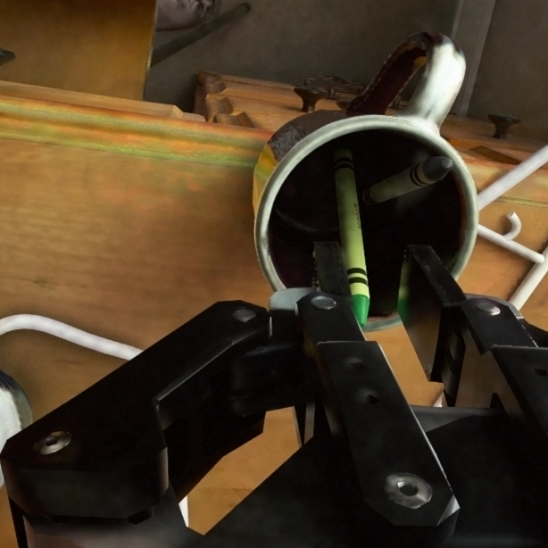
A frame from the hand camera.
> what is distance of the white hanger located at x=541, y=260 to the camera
30.2 centimetres.
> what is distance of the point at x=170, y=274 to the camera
28.8 centimetres.
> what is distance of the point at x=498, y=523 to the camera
7.8 centimetres.
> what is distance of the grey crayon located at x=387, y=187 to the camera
23.4 centimetres.
